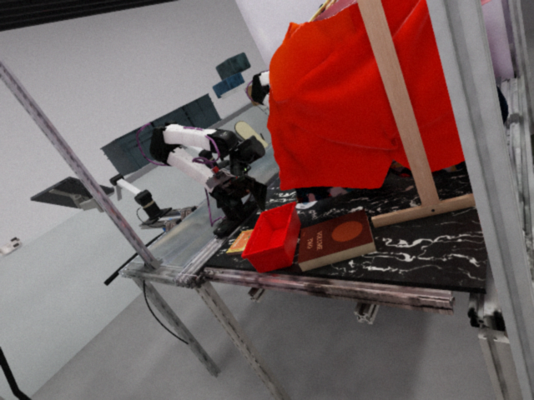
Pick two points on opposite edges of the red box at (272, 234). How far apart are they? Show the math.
Physical size ≈ 12.7 cm
Opposite edges: (254, 227), (296, 245)
Apparent size = sqrt((296 - 254)^2 + (245 - 227)^2) = 46 px
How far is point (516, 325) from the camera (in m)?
0.362
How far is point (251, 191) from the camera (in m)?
0.890
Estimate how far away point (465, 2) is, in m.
0.220
